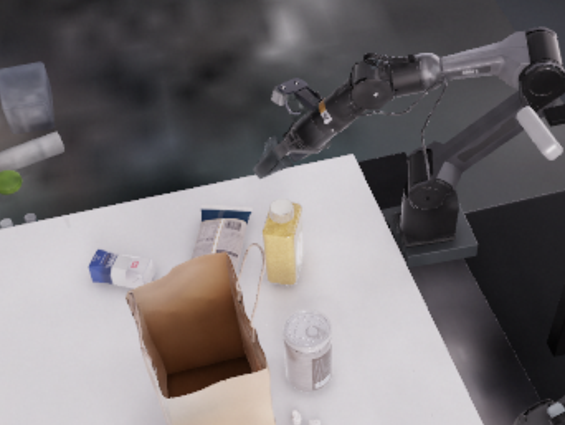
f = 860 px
Give me the depth of the yellow bottle at (x=281, y=243).
A: 1.4 m B: 2.6 m C: 0.7 m D: 5.0 m
=> A
camera to the surface at (x=68, y=76) distance pls
A: 6.8 m B: 4.6 m C: 3.1 m D: 10.1 m
=> C
What's the range from the camera to the can at (x=314, y=326)?
A: 1.3 m B: 2.8 m
=> A
Of the surface at (x=453, y=311) and the brown paper bag at (x=204, y=410), which is a longer way from the camera?
A: the surface at (x=453, y=311) B: the brown paper bag at (x=204, y=410)
=> A
